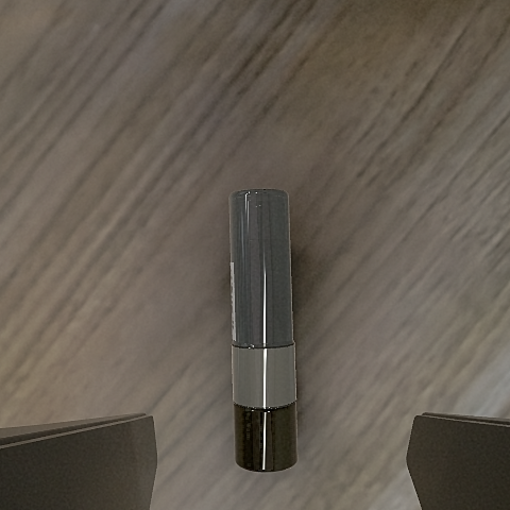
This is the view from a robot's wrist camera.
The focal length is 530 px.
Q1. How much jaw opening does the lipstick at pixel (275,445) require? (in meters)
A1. 0.017 meters

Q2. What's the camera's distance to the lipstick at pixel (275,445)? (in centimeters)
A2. 13.9 centimeters

